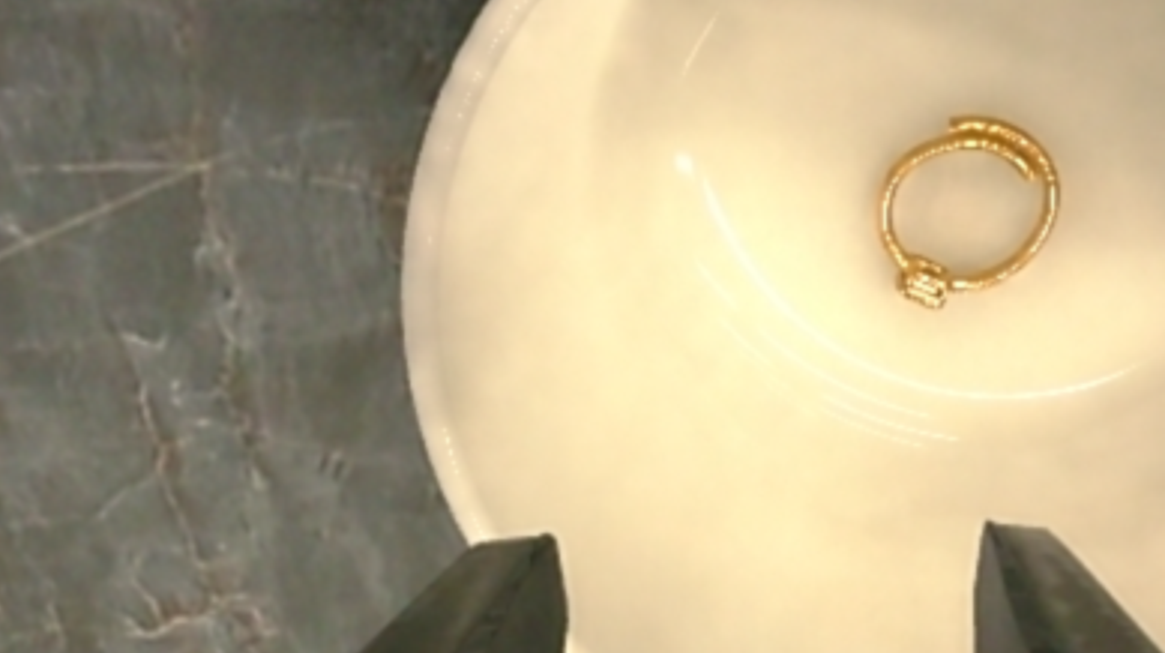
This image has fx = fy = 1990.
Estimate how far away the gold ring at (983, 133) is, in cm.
23.2
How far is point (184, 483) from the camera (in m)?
0.28
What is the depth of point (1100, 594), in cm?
12.7
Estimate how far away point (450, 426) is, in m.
0.20
